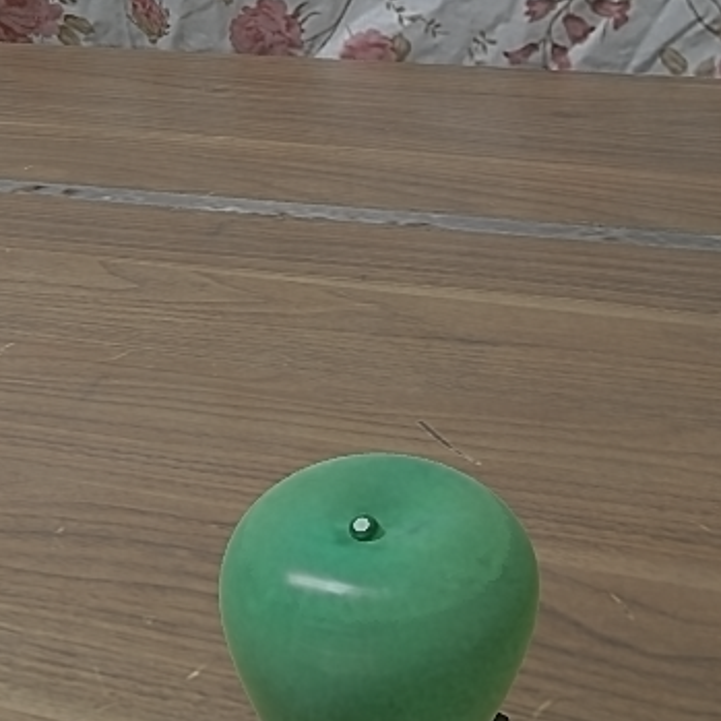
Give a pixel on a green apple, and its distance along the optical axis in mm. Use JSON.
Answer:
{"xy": [362, 622], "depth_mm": 219}

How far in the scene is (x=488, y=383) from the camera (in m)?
0.49

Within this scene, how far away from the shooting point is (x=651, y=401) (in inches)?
18.65

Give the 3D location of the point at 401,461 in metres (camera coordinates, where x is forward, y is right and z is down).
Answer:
(0.258, 0.010, 0.024)

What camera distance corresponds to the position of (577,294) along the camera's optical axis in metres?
0.55

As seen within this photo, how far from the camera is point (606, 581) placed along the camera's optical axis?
1.270 feet

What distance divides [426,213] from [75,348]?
0.22 m

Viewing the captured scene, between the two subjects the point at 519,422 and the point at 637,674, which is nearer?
the point at 637,674

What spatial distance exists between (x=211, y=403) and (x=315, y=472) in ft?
0.78

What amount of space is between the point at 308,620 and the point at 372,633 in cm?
1.3

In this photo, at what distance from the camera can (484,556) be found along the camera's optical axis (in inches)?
9.14

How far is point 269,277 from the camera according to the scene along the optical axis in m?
0.58

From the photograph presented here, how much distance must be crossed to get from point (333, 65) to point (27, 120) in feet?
0.79

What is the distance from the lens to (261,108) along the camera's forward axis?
784mm

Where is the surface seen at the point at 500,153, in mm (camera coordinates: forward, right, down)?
(700, 91, -134)

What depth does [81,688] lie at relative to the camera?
0.36 meters
